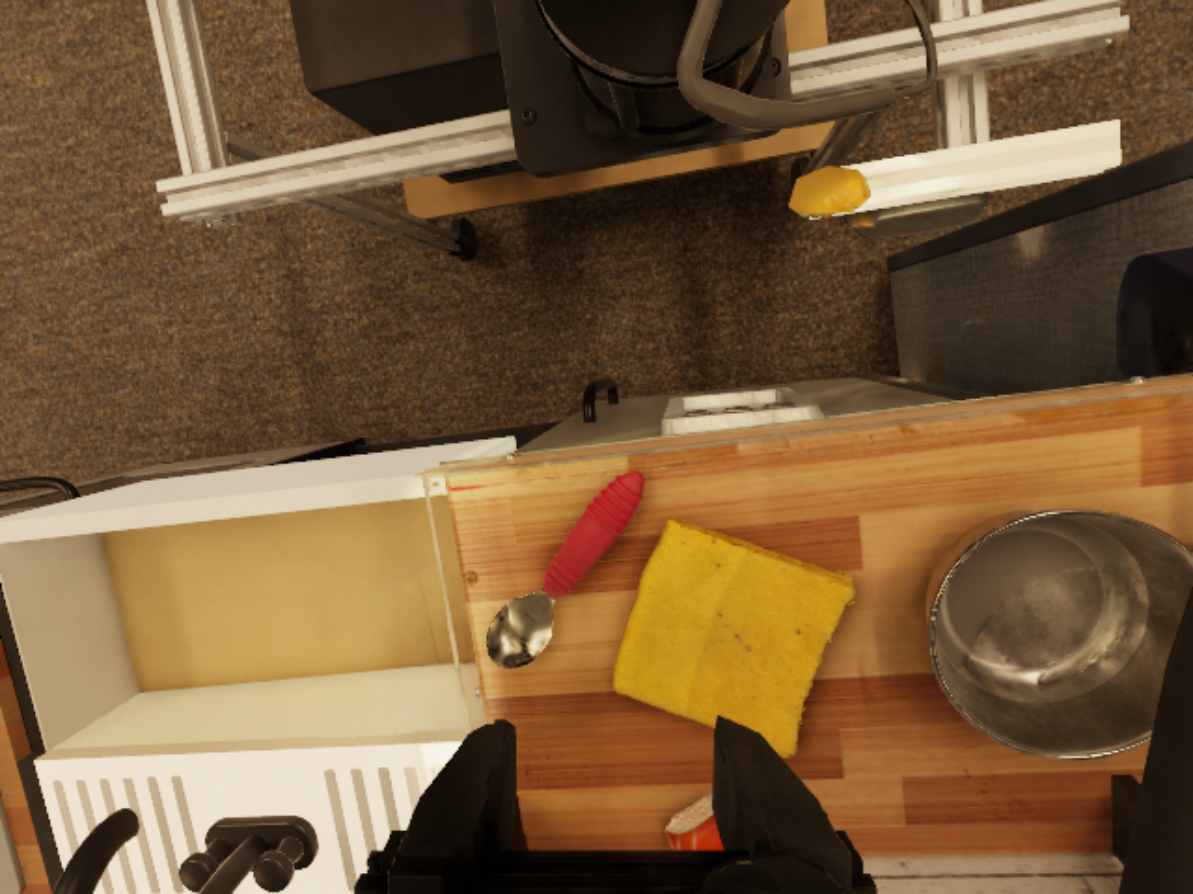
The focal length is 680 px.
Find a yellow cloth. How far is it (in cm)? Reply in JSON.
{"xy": [731, 593], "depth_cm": 35.3}
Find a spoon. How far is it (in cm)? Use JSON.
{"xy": [526, 617], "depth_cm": 38.5}
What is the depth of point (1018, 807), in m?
0.363
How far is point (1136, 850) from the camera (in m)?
0.024
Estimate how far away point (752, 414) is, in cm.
45.3
